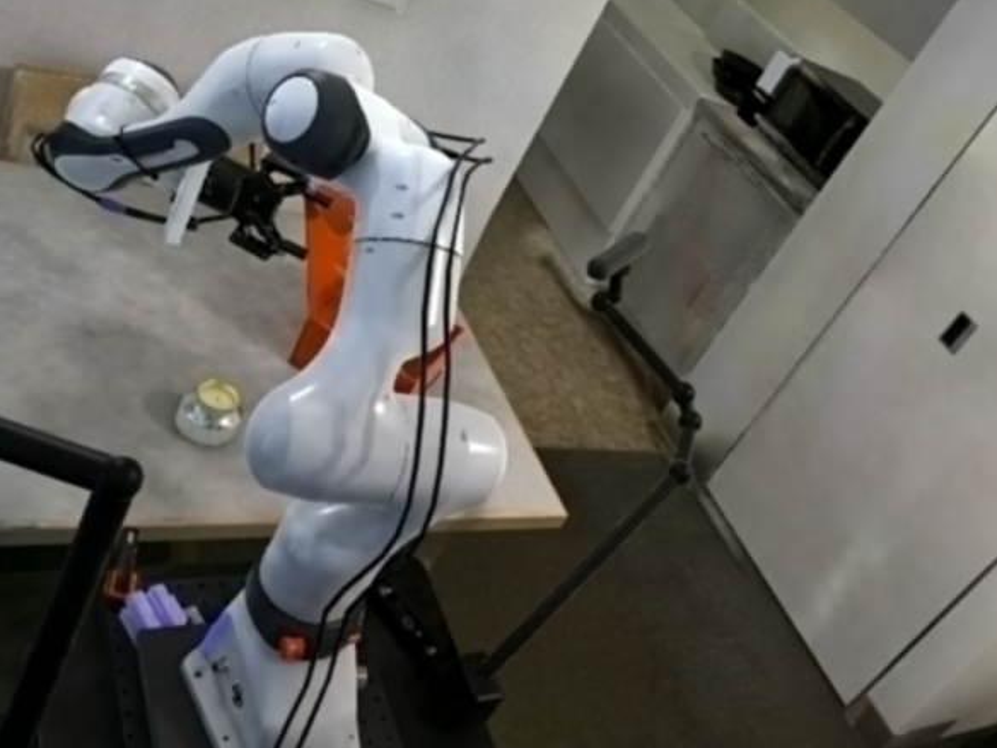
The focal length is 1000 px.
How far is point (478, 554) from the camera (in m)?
2.54
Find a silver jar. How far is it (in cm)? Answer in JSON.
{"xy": [214, 415], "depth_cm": 134.6}
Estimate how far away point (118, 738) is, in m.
1.02
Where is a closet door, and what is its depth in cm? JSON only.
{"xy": [885, 521], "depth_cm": 272.7}
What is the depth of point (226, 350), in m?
1.53
